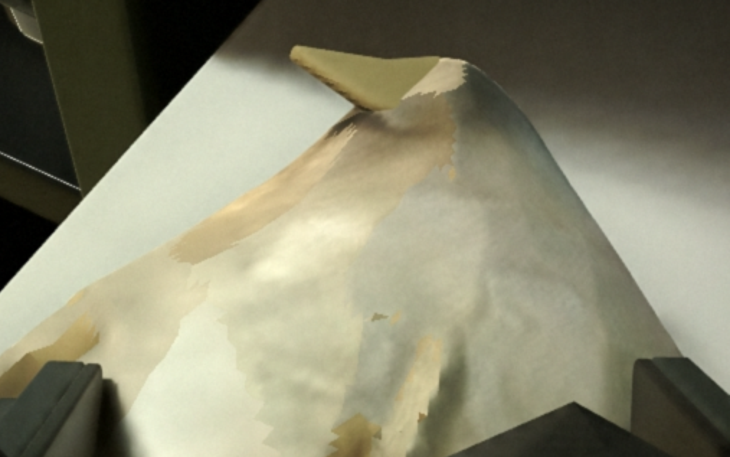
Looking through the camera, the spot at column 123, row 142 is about 0.287 m away.
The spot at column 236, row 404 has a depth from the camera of 0.148 m.
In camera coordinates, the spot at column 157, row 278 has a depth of 0.162 m.
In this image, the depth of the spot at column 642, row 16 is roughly 0.264 m.
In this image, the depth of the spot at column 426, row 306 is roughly 0.157 m.
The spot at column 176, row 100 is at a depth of 0.245 m.
